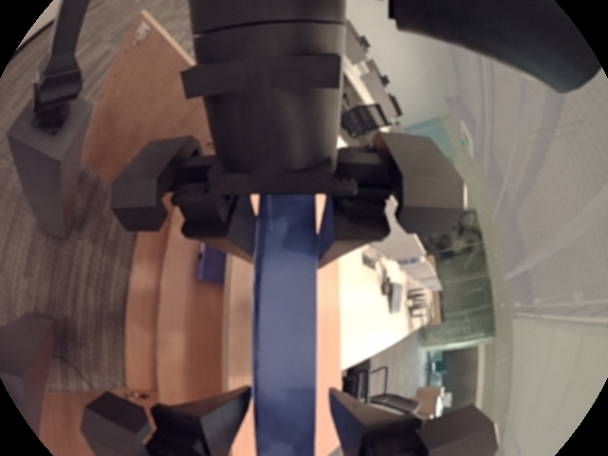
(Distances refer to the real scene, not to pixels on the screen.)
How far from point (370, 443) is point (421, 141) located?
0.500 ft

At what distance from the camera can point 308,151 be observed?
81 millimetres

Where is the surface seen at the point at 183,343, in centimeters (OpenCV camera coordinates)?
(-39.1, 37.5, 62.6)

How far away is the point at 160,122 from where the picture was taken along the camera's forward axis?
538mm

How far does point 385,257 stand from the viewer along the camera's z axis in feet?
5.798

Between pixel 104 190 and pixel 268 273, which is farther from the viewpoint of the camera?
pixel 104 190

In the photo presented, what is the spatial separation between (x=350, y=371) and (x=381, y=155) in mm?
1969

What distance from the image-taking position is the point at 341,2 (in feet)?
0.158

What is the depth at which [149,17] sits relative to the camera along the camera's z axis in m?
0.295

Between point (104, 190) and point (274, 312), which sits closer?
point (274, 312)

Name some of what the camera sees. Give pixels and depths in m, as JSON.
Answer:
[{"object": "blue folder", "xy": [277, 369], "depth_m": 0.119}]

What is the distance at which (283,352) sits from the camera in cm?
12.3

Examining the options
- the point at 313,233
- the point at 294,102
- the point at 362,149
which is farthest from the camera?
the point at 313,233

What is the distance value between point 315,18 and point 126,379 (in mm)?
1274

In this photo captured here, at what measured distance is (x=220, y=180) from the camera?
8.5 centimetres

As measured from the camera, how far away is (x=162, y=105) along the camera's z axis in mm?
494

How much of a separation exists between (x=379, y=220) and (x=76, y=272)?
1.186 metres

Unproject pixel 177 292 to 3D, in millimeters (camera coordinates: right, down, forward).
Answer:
(-412, 208, 662)
